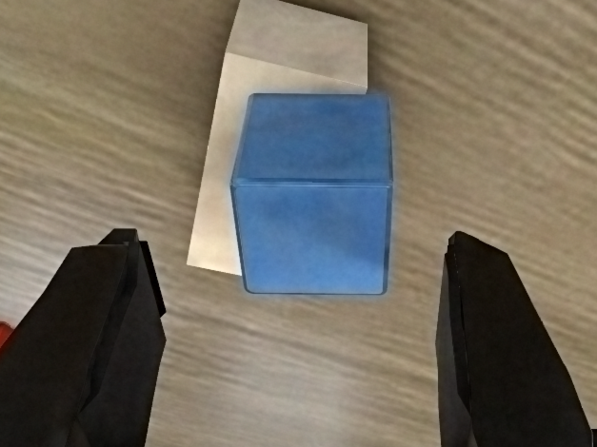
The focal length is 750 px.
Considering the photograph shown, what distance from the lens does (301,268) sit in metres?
0.147

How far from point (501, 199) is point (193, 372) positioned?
0.127 metres

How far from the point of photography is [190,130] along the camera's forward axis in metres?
0.199

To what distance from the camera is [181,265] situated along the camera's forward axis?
9.16 inches

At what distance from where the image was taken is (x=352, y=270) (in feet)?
0.480

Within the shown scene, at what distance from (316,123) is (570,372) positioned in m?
0.160

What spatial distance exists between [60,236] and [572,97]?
150 mm

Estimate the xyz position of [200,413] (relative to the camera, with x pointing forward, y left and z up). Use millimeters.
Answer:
(284, 37, -72)

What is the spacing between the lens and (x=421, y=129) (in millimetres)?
194

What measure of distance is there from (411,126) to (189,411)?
14.9 cm

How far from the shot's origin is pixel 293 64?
153 mm

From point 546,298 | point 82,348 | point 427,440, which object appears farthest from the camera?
point 427,440

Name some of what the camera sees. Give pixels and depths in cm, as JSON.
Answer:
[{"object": "blue cube", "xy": [307, 184], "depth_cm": 13.3}, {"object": "wooden bridge block", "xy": [302, 34], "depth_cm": 16.3}]

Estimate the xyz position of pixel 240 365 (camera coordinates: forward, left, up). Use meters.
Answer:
(0.264, 0.020, -0.050)

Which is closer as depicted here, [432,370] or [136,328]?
[136,328]

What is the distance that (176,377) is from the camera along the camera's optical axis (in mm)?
270

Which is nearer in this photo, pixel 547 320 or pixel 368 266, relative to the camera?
pixel 368 266

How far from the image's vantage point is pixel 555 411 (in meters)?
0.095
